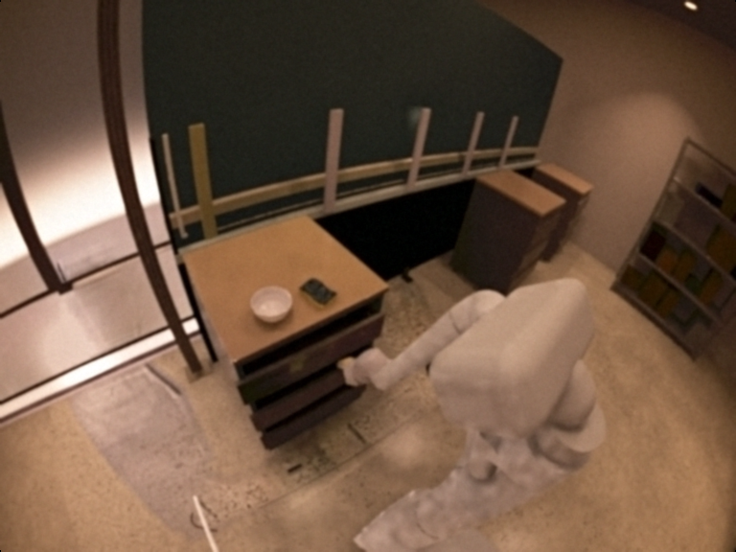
Q1. Judging by depth only, is the point at (420, 520) nearer to the viewer than the white bowl seen at (271, 310)? Answer yes or no.
A1. Yes

Q2. Depth reading at the point at (395, 239)? (Unit: centimeters) Use a full sentence.
A2. In this image, the depth of the point at (395, 239) is roughly 221.4 cm.

Q3. Report the depth value at the point at (599, 535). (Unit: centimeters) Use a full sentence.
A3. The distance from the camera to the point at (599, 535) is 101.0 cm.

Q4. Which one's nearer, the point at (514, 343) or the point at (241, 514)? Use a full sentence.
A4. Of the point at (241, 514) and the point at (514, 343), the one nearer the lens is the point at (514, 343).

Q5. What's the depth to the point at (93, 375)? (Unit: centimeters) Use a full sentence.
A5. The estimated depth of the point at (93, 375) from the camera is 136.0 cm.

Q6. How far is the point at (124, 506) from where the picture was taken? (Unit: centimeters) Use a full sentence.
A6. The point at (124, 506) lies at roughly 92.7 cm from the camera.

Q7. From the white bowl seen at (271, 310), how far is the point at (93, 375)? (Unit: centimeters) Use a full sentence.
A7. The segment joining the white bowl seen at (271, 310) and the point at (93, 375) has a length of 154.4 cm.

